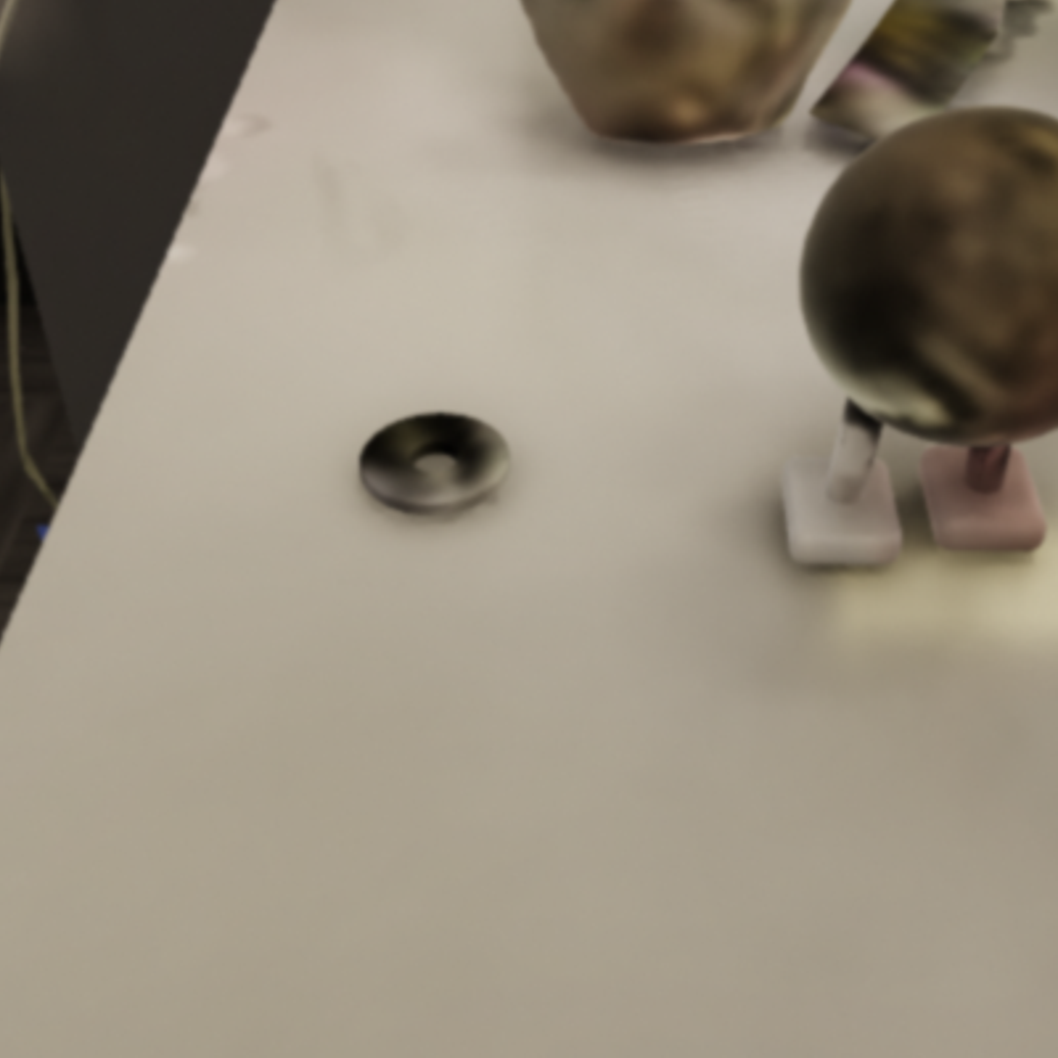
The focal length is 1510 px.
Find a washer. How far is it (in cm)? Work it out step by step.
Position in the image: (395, 440)
Edges: (360, 464), (509, 464)
Span in pixels = 509 - 360 = 149 px
True span ≈ 2.6 cm
Depth = focal length · true span / span in pixels = 1510 · 2.6 / 149 = 26.3 cm
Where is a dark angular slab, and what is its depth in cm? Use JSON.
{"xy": [911, 78], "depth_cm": 36.0}
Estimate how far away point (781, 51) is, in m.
0.33
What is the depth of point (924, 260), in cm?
19.7
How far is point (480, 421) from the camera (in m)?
0.27
